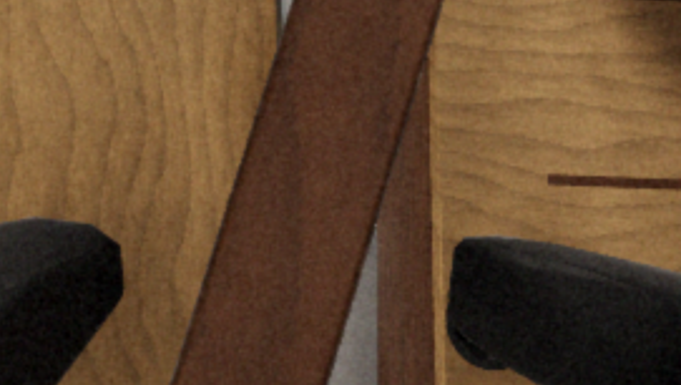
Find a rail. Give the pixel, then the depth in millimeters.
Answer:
(237, 361), 75 millimeters

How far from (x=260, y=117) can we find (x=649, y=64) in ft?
0.284

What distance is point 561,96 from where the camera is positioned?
139 mm

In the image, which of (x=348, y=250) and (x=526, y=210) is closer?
(x=348, y=250)

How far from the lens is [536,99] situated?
0.454ft

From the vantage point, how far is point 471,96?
13.7 cm

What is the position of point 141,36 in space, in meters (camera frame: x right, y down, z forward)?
(-0.040, -0.032, 0.188)

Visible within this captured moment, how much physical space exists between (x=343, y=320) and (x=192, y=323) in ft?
0.039

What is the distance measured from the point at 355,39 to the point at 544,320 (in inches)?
1.03

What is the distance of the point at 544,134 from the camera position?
0.137 meters

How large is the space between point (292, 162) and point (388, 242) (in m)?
0.099

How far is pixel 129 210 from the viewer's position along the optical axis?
181mm

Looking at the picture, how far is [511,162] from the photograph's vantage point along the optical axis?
136 millimetres

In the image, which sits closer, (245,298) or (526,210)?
(245,298)

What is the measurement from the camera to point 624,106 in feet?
0.459

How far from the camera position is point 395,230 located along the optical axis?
165mm

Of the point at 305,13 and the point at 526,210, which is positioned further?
the point at 526,210

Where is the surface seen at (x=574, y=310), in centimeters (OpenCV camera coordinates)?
(1.7, 0.9, 7.0)
